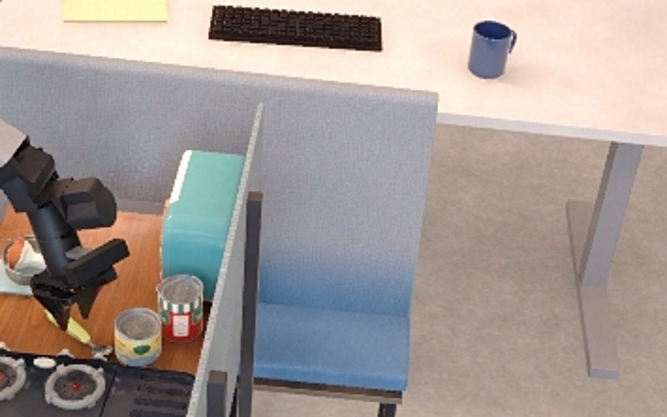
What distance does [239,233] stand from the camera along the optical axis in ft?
5.622

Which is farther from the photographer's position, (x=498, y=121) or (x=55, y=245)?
(x=498, y=121)

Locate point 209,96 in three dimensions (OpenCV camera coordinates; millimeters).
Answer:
(-209, -189, 2042)

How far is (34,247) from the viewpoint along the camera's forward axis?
6.405 ft

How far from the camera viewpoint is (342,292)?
2.188 metres

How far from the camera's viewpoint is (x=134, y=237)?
2014mm

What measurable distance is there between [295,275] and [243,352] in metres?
0.257

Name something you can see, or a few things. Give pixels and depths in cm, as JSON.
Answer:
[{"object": "blue mug", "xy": [496, 34], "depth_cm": 245.9}, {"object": "keyboard", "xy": [337, 27], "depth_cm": 252.8}, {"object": "tomato can", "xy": [179, 288], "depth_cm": 180.9}]

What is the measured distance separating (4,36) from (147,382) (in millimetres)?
1020

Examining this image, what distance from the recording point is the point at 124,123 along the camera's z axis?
81.59 inches

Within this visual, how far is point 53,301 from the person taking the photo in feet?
5.803

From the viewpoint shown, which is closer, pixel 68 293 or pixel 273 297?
pixel 68 293

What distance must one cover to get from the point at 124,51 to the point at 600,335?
130.4cm

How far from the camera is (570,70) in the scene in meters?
2.502

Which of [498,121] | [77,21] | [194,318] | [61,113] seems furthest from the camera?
[77,21]

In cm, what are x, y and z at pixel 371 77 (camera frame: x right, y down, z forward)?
(7.5, -26.2, 241.6)

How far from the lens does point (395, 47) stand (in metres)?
2.519

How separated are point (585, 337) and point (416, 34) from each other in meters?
0.864
